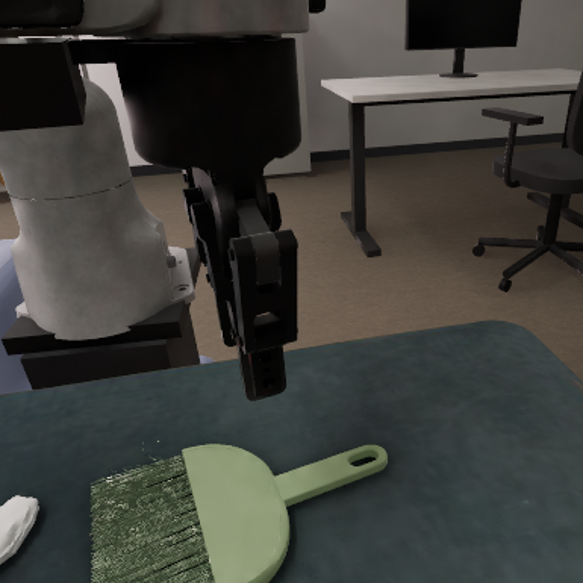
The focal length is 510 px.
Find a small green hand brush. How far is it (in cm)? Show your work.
Pixel: (221, 501)
Opposite edges: (91, 576), (383, 448)
Span in pixels = √((383 - 91)² + (576 - 448)²) = 319 px
Real span ≈ 19.6 cm
Distance = focal length × real span / span in pixels = 510 × 19.6 / 319 = 31.3 cm
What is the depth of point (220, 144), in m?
0.201
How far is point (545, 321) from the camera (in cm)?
189.1
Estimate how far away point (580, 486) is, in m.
0.351
